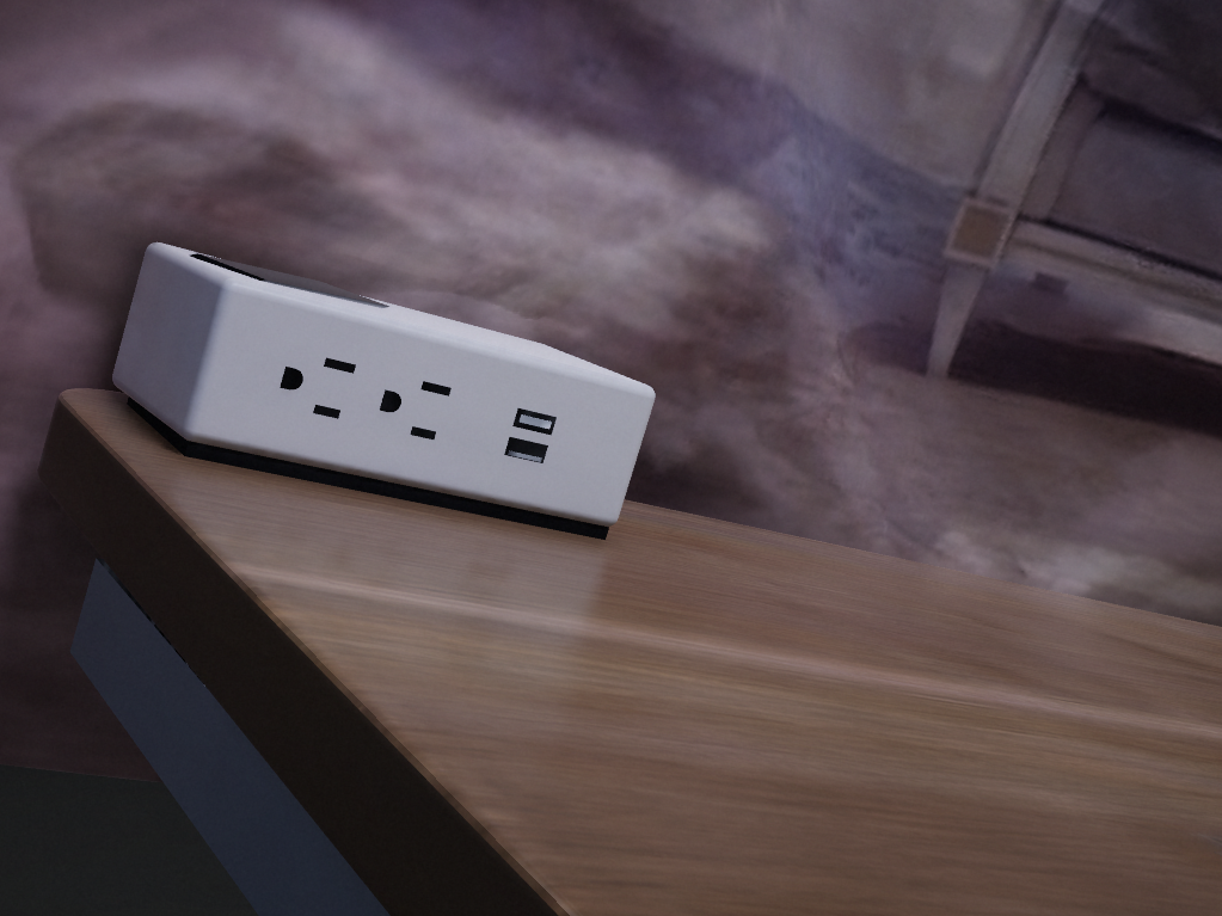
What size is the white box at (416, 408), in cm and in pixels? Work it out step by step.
Physical size ≈ 15.2 cm
Edges: (123, 337), (635, 461)
Apparent size = sqrt((635 - 123)^2 + (461 - 337)^2) = 527 px
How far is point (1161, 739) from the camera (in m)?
0.494
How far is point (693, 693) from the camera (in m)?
0.383
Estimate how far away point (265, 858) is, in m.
0.330
